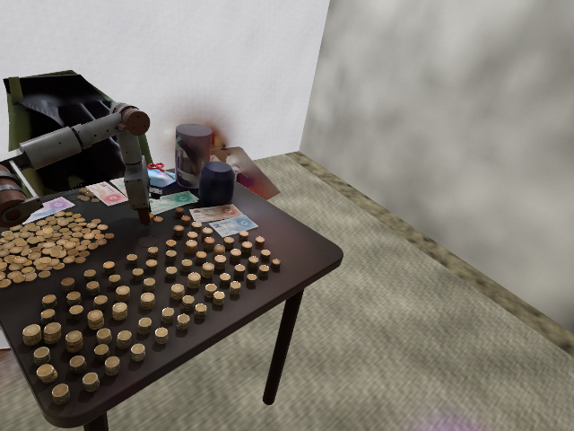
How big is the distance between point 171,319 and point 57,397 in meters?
0.24

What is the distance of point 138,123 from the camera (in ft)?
2.75

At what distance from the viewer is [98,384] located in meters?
0.63

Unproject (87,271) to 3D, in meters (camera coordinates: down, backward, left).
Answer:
(0.125, -0.828, 0.449)

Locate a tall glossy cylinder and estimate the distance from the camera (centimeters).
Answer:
[188, 153], 120.0 centimeters

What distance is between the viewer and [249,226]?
113.5 cm

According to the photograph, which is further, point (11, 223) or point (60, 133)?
point (60, 133)

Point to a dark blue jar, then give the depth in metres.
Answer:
(219,184), 1.151 metres

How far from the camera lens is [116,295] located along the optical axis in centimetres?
79.5

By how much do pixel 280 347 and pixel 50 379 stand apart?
0.79 m

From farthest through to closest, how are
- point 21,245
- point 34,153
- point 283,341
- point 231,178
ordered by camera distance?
point 283,341 > point 231,178 > point 21,245 > point 34,153

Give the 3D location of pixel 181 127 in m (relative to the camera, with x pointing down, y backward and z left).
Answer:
(-0.283, -1.214, 0.346)

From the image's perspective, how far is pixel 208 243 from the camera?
1.00m

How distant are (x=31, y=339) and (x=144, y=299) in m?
0.21

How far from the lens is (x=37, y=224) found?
0.96 m

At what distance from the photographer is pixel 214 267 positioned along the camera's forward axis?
3.104 feet

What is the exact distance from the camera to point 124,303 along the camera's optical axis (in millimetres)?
767

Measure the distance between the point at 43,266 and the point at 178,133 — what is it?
1.812 ft

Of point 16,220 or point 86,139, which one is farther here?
point 86,139
